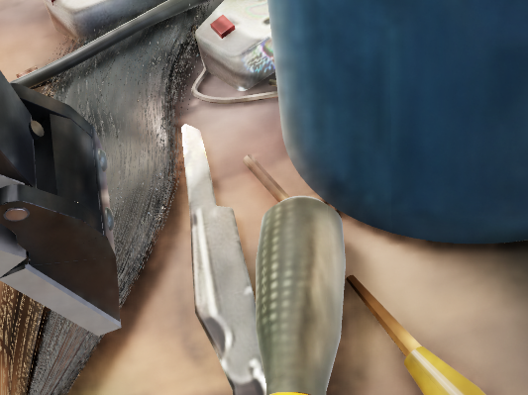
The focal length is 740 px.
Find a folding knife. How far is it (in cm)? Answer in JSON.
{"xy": [215, 255], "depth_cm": 30.0}
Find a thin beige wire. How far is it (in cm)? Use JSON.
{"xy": [241, 99], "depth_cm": 36.7}
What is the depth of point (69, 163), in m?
0.134
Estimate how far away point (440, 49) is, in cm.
22.5
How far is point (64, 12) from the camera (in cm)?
41.6
